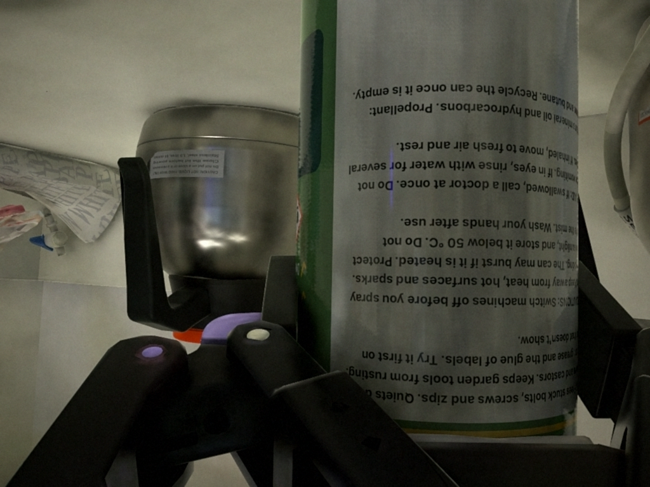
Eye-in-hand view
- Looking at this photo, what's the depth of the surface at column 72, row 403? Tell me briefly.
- 100 millimetres from the camera.
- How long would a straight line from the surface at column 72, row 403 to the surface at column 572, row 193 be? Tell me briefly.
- That's roughly 104 millimetres.
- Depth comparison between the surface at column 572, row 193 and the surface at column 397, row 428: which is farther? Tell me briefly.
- I think the surface at column 572, row 193.
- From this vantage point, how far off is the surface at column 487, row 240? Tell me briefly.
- I'd estimate 124 millimetres.
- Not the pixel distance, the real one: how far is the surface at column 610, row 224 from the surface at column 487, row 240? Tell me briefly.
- 382 millimetres or so.
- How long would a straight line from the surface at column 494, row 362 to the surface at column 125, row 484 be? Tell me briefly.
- Looks like 68 millimetres.
